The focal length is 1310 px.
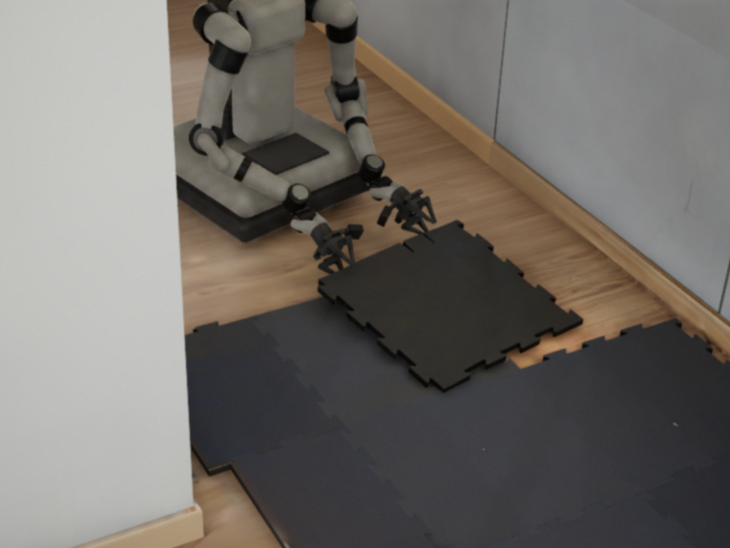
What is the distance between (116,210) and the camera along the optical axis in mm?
2210

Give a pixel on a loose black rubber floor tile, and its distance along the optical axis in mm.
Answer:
[420, 305], 3304 mm

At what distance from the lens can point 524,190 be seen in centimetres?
391.2

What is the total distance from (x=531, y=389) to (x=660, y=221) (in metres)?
0.626

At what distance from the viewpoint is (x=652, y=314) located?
11.204 feet

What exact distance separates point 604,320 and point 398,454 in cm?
78.0

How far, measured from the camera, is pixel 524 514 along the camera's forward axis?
276.2 cm

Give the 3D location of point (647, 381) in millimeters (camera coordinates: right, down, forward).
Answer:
(679, 258, 3152)

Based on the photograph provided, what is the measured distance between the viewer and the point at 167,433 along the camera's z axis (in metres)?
2.524

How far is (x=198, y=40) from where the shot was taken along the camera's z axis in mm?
4752

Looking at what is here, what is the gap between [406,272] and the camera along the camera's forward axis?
3401 mm

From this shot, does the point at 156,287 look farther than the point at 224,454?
No

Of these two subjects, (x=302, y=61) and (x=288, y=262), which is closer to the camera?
(x=288, y=262)

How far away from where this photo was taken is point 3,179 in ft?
6.817

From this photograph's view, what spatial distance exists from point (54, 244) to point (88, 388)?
317 millimetres

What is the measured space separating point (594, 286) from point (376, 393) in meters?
0.773

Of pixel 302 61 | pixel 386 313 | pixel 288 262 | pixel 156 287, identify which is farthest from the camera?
pixel 302 61

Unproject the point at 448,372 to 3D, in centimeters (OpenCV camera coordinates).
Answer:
(20.0, 23.5, 312.6)
